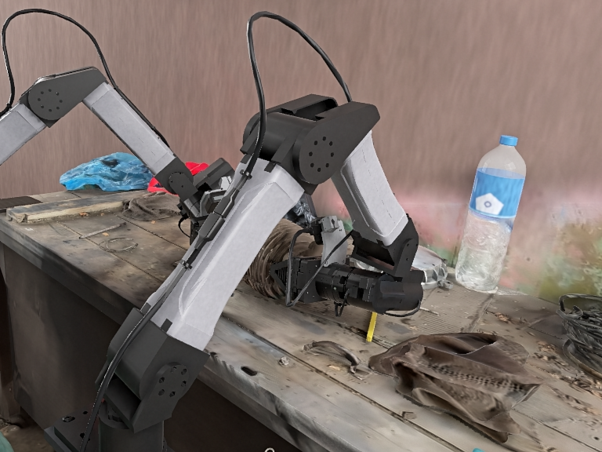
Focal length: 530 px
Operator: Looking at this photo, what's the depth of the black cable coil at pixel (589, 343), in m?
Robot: It's about 0.887 m away.
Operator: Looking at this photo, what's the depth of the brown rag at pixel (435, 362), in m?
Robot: It's about 0.758 m away.
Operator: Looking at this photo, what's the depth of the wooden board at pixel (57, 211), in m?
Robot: It's about 1.194 m away.
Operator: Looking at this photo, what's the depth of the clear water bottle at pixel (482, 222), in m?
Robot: It's about 1.018 m away.
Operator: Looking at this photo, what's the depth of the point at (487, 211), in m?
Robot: It's about 1.008 m away.
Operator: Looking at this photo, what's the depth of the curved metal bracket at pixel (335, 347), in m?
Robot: It's about 0.769 m away.
